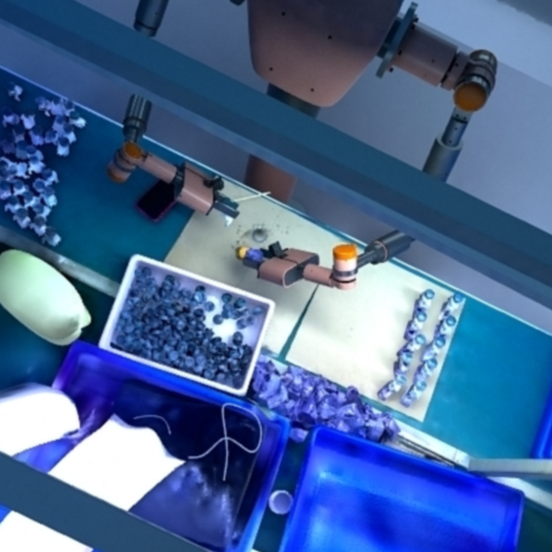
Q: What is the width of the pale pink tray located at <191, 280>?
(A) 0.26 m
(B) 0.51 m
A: (A) 0.26 m
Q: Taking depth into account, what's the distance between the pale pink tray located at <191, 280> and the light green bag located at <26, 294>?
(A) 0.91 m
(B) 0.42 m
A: (B) 0.42 m
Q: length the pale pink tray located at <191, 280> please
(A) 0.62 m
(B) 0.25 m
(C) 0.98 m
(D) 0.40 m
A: (D) 0.40 m
